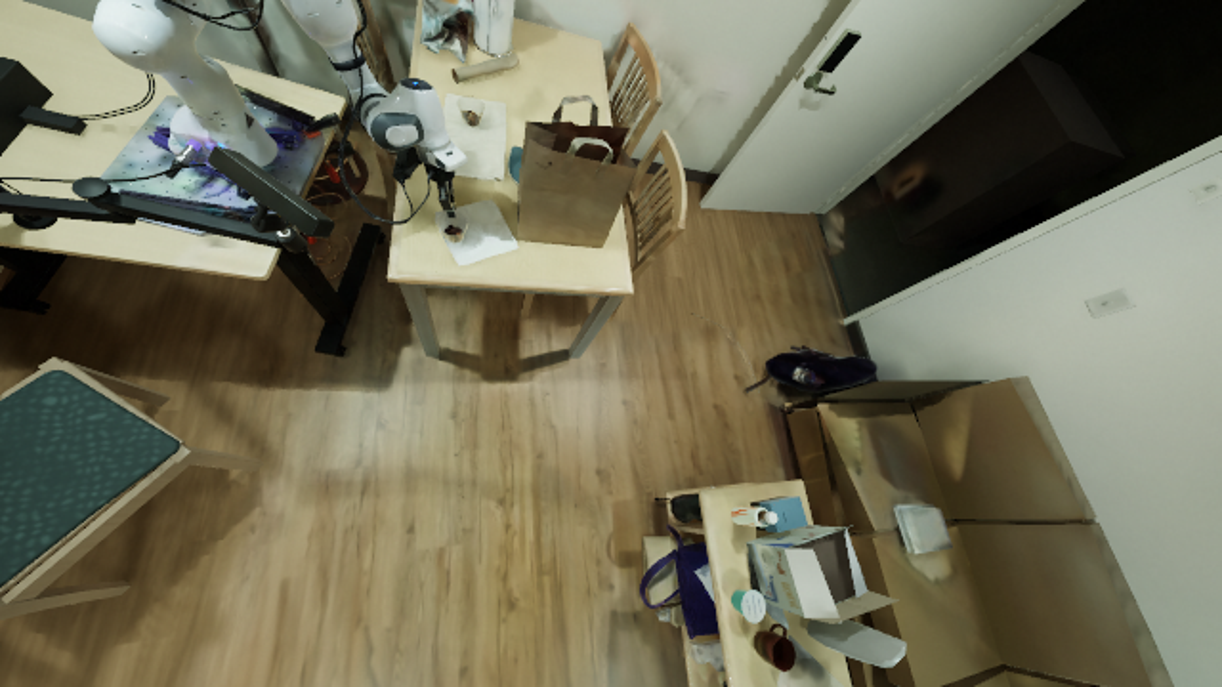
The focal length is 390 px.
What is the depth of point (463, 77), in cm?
143.3
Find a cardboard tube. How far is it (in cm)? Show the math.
Location: (501, 62)
Edge pixels: (452, 76), (518, 59)
Apparent size = sqrt((518 - 452)^2 + (76 - 59)^2) = 68 px
Actual size: about 27.0 cm
Distance = focal length * actual size / apparent size = 390 * 27.0 / 68 = 154.9 cm
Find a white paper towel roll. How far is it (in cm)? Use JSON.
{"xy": [499, 27], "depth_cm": 146.8}
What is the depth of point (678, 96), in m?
2.163
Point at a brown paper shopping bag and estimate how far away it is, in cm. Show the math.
Location: (585, 174)
Edge pixels: (570, 245), (586, 95)
Apparent size = sqrt((586 - 570)^2 + (245 - 95)^2) = 151 px
Actual size: about 44.6 cm
Distance = focal length * actual size / apparent size = 390 * 44.6 / 151 = 115.2 cm
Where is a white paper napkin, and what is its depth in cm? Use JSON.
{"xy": [489, 243], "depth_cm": 125.7}
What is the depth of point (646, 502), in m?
1.890
